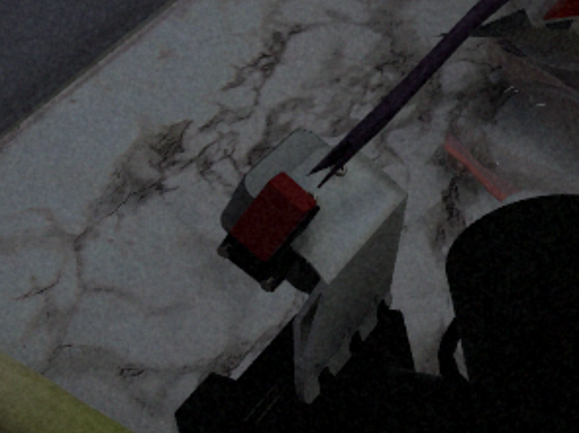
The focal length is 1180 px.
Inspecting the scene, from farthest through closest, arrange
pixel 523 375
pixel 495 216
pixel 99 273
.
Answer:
1. pixel 99 273
2. pixel 495 216
3. pixel 523 375

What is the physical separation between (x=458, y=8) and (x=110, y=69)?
0.931 ft

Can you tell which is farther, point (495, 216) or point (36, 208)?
point (36, 208)

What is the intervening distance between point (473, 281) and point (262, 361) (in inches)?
3.79

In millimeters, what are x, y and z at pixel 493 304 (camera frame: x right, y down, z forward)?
(54, 23, 317)

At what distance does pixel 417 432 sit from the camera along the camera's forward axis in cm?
38.8

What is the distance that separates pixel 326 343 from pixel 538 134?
458 millimetres

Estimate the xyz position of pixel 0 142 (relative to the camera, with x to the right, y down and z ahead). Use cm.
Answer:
(-17.2, -4.5, 70.0)

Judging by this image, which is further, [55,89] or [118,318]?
[55,89]

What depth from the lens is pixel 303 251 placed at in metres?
0.368

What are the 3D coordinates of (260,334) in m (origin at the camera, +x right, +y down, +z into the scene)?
(-0.016, 0.063, 0.634)

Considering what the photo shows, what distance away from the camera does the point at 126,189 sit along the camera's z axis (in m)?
0.693

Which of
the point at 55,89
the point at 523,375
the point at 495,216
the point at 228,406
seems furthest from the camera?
the point at 55,89

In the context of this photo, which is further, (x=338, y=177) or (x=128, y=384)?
(x=128, y=384)

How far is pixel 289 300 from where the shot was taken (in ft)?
2.151

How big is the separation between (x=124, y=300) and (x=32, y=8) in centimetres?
18.6

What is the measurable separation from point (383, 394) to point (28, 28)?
0.386m

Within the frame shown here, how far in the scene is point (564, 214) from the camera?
343 mm

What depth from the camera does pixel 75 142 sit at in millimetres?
713

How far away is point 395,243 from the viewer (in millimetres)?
412

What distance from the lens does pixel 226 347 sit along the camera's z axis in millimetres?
623

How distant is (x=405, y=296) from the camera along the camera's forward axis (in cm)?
67.5

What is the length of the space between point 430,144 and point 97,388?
0.299 m
